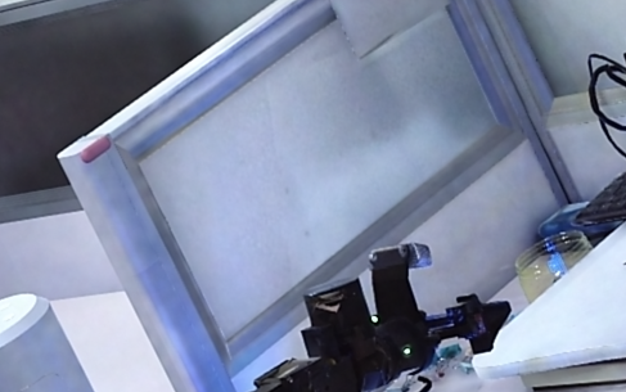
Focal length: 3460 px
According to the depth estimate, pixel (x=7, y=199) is 4.9 m from the camera.
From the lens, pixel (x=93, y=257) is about 4.8 m away.
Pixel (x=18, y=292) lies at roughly 5.0 m from the camera.
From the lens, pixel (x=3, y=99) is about 4.8 m away.
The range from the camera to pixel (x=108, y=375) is 4.5 m.
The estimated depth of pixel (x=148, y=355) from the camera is 4.5 m.
